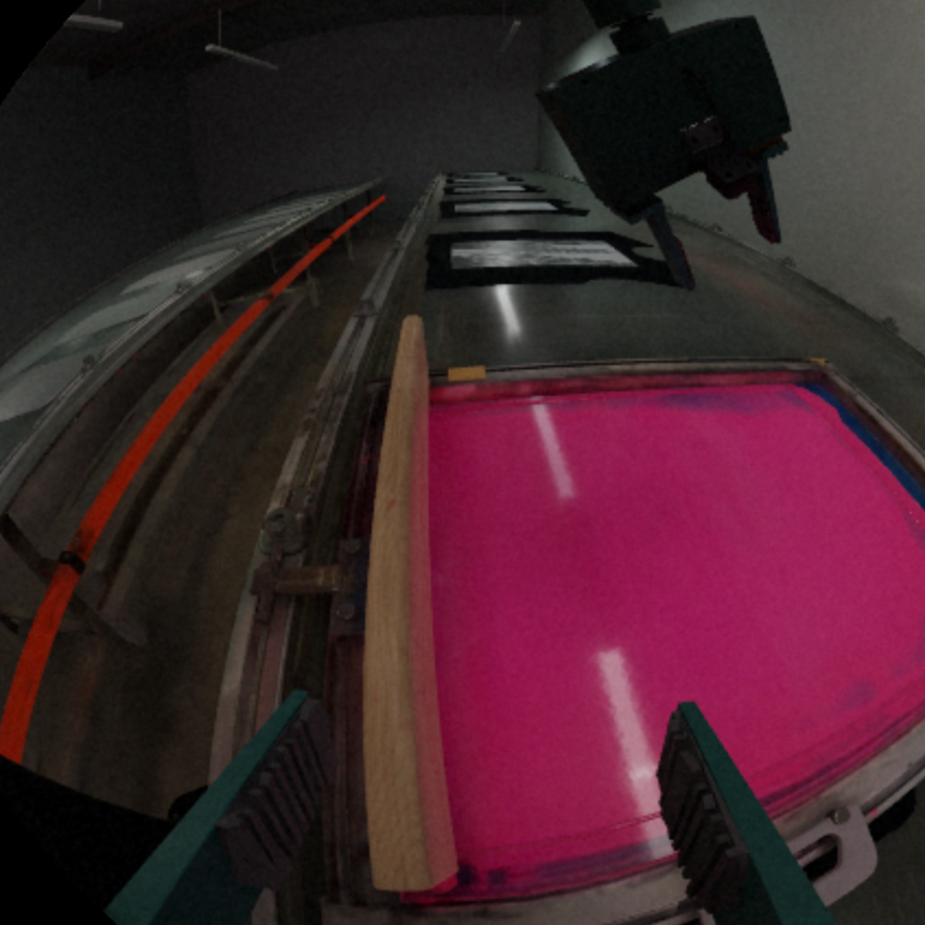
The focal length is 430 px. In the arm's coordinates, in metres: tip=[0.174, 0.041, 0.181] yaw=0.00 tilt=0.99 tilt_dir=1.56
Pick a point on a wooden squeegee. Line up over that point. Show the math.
Wooden squeegee: at (403, 860)
Where the gripper would land: (507, 800)
Error right in the image ≈ -0.034 m
Error up in the image ≈ -0.036 m
Image right, in the arm's axes = (cos(yaw), sin(yaw)) = (cos(0.00), sin(0.00)) = (1.000, 0.000)
Image up, in the arm's axes = (-sin(yaw), cos(yaw)) = (0.000, 1.000)
Move = error right * image right + error up * image up = -0.034 * (1.000, 0.000) + (-0.036) * (0.000, 1.000) = (-0.034, -0.036) m
Target = tip + move = (0.174, 0.041) + (-0.034, -0.036) = (0.140, 0.005) m
Distance to move = sqrt((-0.034)^2 + (-0.036)^2) = 0.050 m
Lined up before the move (within 0.02 m)? 0.050 >= 0.02, so no
